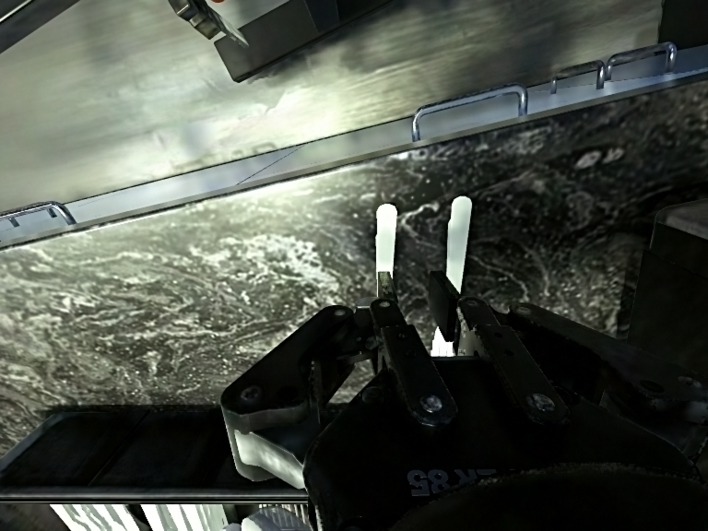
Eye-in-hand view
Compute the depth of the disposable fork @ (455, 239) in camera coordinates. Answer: 20 cm
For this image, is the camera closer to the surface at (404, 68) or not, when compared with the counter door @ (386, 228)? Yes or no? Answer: No
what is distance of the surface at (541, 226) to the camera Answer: 21 cm
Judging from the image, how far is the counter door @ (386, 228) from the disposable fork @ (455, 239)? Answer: 5 cm
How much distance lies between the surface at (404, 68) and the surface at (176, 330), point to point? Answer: 91 cm
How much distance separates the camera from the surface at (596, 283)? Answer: 22 cm
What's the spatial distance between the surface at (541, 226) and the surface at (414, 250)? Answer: 9 cm
